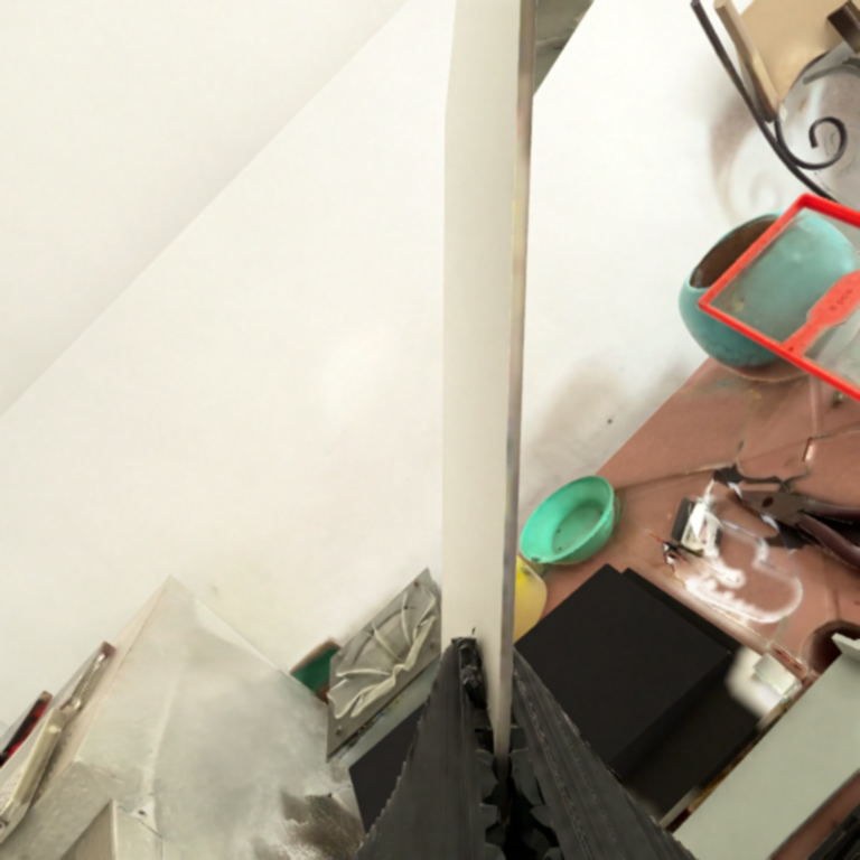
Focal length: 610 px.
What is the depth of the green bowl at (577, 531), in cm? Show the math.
True span ~ 11.3 cm
Opposite edges: (535, 561), (611, 486)
Span in pixels = sqrt((611 - 535)**2 + (561 - 486)**2) = 107 px
Distance = focal length * true span / span in pixels = 610 * 11.3 / 107 = 64.4 cm
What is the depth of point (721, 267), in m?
0.677
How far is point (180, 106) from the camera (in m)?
0.736
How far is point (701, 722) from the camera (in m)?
0.409
